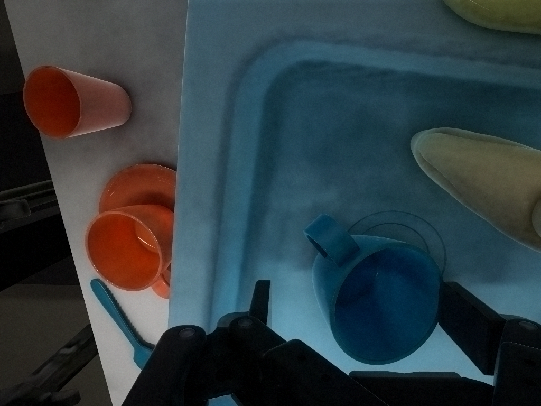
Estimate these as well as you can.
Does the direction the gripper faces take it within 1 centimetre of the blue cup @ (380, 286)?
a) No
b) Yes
a
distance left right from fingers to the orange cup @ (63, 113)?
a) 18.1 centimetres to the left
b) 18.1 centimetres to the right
a
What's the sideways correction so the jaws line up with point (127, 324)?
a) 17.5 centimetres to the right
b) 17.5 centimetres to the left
b
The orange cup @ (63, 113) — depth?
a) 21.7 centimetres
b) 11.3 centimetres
a
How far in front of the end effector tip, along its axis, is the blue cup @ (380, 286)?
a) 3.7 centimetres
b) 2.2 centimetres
b
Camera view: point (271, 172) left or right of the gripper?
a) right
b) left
b
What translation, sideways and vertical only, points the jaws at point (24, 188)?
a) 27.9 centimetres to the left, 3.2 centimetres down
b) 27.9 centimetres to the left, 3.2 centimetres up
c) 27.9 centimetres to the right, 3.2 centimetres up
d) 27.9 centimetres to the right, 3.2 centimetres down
b
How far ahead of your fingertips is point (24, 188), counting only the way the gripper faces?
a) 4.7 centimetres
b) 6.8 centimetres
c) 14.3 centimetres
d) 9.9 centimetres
c
